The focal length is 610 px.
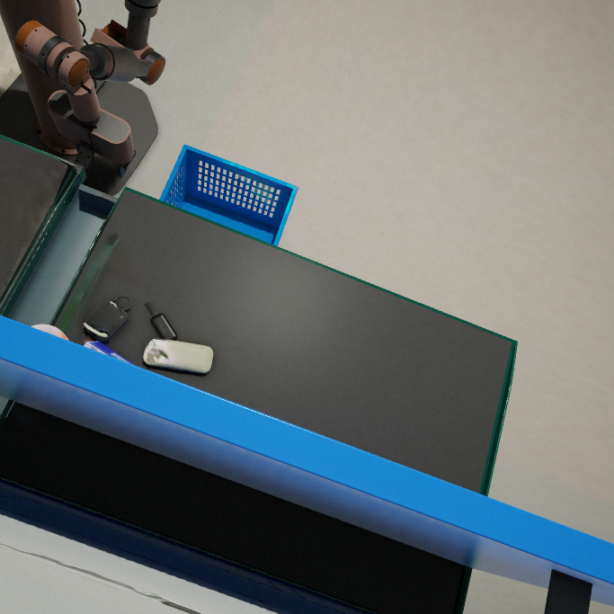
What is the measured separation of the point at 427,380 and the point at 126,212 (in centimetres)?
54.6

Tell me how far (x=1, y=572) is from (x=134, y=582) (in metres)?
0.122

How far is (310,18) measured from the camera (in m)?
2.274

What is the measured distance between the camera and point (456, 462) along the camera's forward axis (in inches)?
37.07

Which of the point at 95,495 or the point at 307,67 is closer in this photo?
the point at 95,495

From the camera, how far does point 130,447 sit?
0.857 m

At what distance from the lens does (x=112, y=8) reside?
2121 millimetres

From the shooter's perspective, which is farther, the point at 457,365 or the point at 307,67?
the point at 307,67

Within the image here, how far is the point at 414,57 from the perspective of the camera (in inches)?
91.05

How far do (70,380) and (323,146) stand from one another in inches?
73.32

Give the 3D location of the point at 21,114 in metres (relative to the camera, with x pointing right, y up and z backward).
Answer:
(-0.901, 0.607, -1.913)

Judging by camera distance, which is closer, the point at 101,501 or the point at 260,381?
the point at 101,501

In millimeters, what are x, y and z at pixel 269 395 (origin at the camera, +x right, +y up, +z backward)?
(-57, -133, -917)

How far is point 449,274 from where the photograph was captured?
6.737ft

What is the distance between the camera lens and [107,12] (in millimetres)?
2112

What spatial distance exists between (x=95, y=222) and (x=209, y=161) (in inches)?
29.88

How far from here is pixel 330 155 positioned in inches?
82.93
